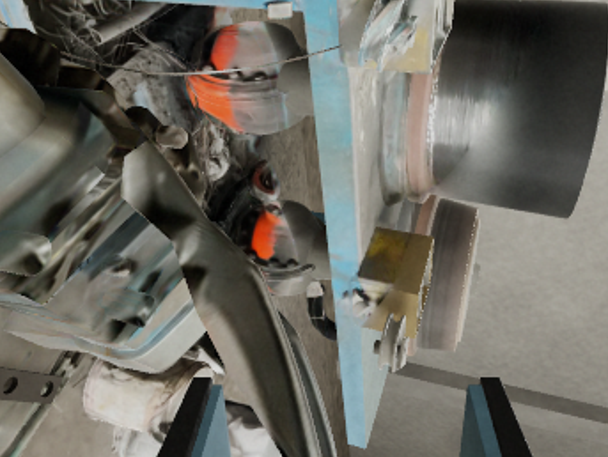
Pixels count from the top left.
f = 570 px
<question>Is point x=91, y=278 nearer the camera than point x=362, y=388, or is it the reverse?</question>
<answer>point x=91, y=278</answer>
<question>What's farther from the viewpoint: point x=132, y=314 or point x=474, y=112?</question>
<answer>point x=474, y=112</answer>
<question>Depth of point x=172, y=387 minus depth of point x=22, y=339? No need to be exact.</question>
<answer>142 centimetres</answer>
<question>If I'm looking through this camera, how far away is point x=23, y=293? No need to be exact.</question>
<answer>23 centimetres</answer>
<question>If I drew a straight line from point x=362, y=388 to point x=22, y=339, how long would it be? No need to be exact.</question>
<answer>155 centimetres</answer>
<question>How far are point x=23, y=293 and point x=172, y=387 from each other? No need to be exact.</question>
<answer>168 centimetres</answer>
